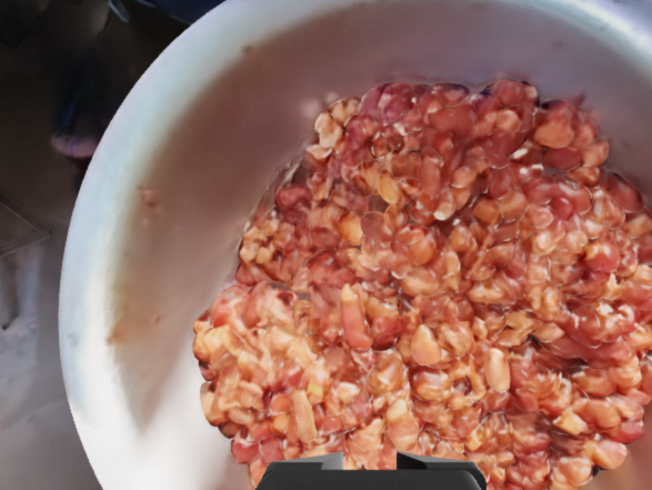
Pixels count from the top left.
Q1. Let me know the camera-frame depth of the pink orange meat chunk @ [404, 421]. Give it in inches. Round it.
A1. 10

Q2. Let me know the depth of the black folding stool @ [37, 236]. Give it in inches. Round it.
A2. 26

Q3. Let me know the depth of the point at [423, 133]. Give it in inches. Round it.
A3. 11

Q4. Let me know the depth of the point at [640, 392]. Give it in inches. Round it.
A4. 9

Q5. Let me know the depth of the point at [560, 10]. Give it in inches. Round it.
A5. 9

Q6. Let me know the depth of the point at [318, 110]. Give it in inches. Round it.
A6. 13

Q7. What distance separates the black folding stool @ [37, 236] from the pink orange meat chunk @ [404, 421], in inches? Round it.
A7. 27

